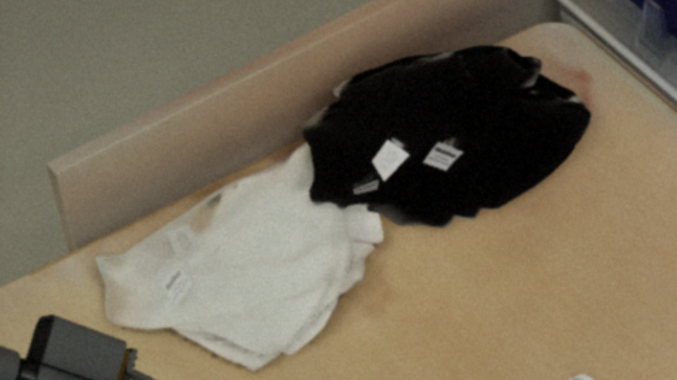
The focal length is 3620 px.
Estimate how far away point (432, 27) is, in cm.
482.7
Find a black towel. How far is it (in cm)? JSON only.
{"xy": [486, 64], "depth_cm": 464.9}
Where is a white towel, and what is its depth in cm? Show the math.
Location: (270, 291)
Endpoints: (143, 328), (344, 219)
Size in pixels = sqrt((344 - 143)**2 + (328 - 219)**2) = 229 px
Real size ~ 28.8 cm
Depth = focal length * real size / size in pixels = 3620 * 28.8 / 229 = 455.3 cm
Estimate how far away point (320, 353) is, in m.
4.467
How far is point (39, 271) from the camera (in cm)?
463.4
